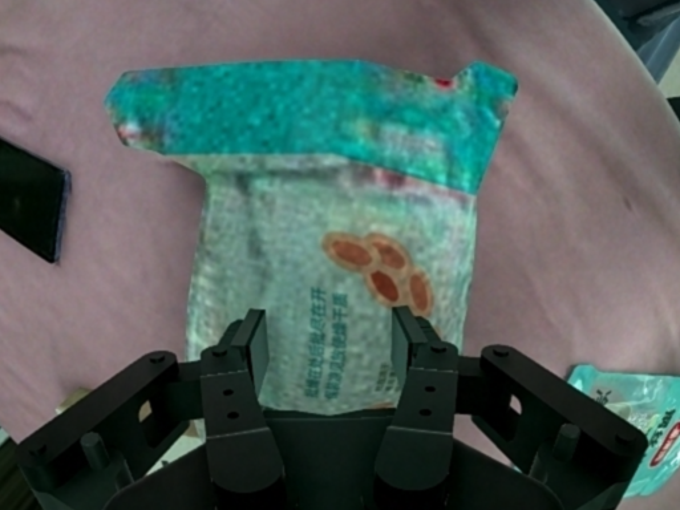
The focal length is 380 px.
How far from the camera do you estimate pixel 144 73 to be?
0.463 feet

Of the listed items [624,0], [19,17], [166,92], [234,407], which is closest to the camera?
[234,407]

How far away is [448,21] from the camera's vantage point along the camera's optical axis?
205 millimetres

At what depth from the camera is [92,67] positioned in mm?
211

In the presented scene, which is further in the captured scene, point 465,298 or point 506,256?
point 506,256

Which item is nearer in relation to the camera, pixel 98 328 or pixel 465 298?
pixel 465 298

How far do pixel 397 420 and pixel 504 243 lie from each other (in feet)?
0.656

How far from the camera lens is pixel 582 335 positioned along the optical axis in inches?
10.08

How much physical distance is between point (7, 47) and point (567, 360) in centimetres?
53.8

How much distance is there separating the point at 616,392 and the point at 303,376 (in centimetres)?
29.1

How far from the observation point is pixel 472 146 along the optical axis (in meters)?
0.149

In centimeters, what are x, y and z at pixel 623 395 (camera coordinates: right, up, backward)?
(25.4, -12.8, -26.2)

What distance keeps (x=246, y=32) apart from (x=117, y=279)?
0.195 metres

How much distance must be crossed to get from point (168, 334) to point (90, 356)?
0.087m

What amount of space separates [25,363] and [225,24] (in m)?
0.350

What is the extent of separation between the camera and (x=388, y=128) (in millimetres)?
143

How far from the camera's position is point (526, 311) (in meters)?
0.251

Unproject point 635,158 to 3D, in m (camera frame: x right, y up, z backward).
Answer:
(0.224, 0.070, -0.222)

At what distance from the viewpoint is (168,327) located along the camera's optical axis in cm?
25.7

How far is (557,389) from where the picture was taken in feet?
0.266

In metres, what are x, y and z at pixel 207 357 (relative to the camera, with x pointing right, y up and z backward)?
(-0.038, -0.030, -0.104)

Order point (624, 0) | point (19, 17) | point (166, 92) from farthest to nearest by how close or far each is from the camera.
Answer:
point (624, 0) → point (19, 17) → point (166, 92)
